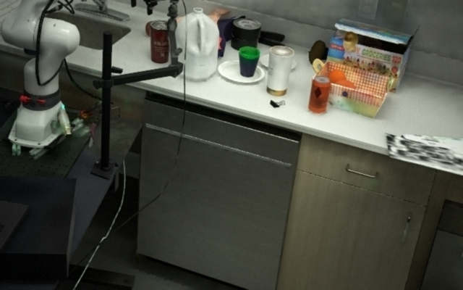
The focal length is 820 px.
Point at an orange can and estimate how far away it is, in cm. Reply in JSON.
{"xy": [318, 92], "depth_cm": 280.4}
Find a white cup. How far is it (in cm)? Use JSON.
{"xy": [278, 84], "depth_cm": 291.0}
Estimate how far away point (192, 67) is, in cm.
294.3
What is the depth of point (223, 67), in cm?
307.4
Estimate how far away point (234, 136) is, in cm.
289.0
